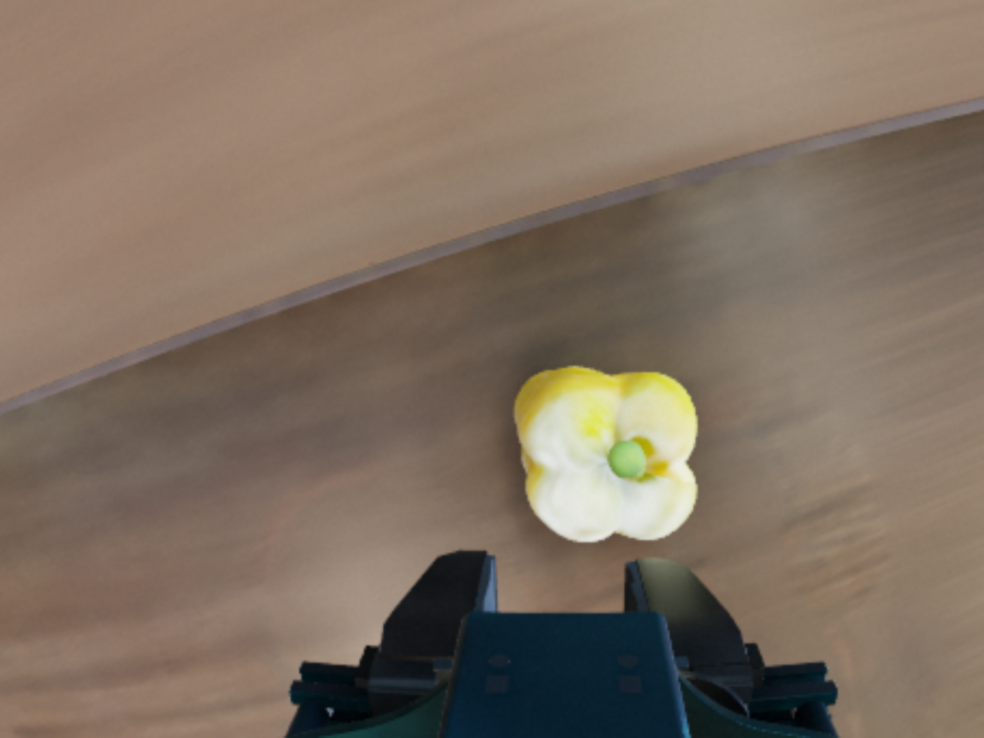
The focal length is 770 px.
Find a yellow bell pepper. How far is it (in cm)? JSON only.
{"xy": [573, 448], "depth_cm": 20.0}
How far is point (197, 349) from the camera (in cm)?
24.6
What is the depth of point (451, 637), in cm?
12.9
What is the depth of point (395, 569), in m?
0.245
